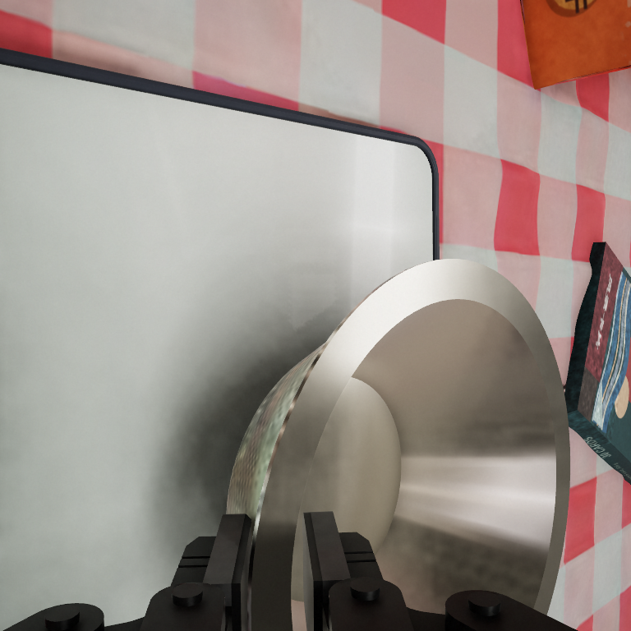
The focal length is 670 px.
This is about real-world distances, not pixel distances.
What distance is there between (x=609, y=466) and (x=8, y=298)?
0.368 m

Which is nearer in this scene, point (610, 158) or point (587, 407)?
point (587, 407)

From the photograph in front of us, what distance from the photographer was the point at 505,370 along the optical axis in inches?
8.15

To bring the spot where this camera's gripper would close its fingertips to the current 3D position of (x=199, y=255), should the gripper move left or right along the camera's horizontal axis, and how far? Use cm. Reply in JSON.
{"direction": "left", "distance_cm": 2.4}

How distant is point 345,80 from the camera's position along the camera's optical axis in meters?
0.236

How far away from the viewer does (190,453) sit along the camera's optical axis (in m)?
0.187

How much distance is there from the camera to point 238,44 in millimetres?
202

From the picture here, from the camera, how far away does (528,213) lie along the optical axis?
327mm

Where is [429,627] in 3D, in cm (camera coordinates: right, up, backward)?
(1.8, -5.0, -10.9)

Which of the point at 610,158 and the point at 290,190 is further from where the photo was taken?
the point at 610,158

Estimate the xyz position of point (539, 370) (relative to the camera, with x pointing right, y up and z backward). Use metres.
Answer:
(0.068, -0.017, -0.205)

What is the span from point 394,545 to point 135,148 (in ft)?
0.484

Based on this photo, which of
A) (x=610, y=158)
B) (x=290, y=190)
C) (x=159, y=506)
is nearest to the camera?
(x=159, y=506)

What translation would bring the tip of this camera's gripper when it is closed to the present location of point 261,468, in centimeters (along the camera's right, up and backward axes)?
(-0.4, 2.1, -0.1)

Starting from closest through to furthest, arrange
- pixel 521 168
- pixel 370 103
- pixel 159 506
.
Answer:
pixel 159 506
pixel 370 103
pixel 521 168

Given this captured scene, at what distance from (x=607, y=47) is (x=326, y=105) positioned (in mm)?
154

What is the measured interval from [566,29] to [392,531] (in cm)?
23.9

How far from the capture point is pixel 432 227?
0.265 meters

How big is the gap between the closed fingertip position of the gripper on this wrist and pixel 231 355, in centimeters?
6.8

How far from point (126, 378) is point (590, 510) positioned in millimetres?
312

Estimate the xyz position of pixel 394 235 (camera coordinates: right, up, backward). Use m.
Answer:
(0.029, 0.030, -0.248)

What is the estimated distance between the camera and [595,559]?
15.61 inches

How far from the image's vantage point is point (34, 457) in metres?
0.157

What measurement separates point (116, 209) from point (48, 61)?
1.45 inches

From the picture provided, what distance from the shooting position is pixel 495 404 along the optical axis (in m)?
0.215

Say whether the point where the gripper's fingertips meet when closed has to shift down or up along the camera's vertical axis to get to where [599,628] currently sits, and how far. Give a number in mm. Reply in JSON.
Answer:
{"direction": "down", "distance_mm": 134}
